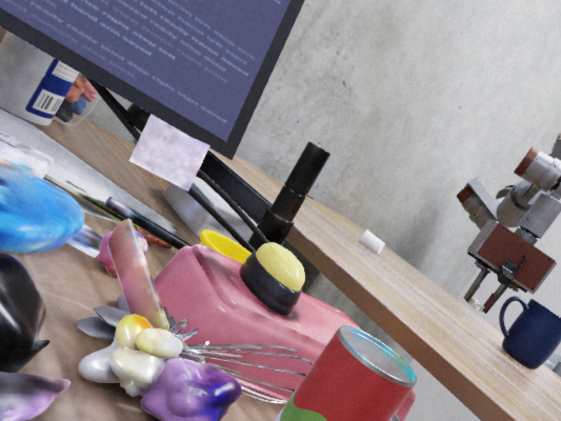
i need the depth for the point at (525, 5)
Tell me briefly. The camera sees the point at (525, 5) at a depth of 1.601 m.
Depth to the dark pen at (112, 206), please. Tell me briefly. From the lens, the dark pen at (112, 206) is about 0.559 m away.
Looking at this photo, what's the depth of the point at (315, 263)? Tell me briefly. The point at (315, 263) lies at roughly 0.721 m from the camera.
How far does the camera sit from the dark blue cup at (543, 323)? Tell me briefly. The z-distance from the camera to the dark blue cup at (543, 323) is 0.874 m.
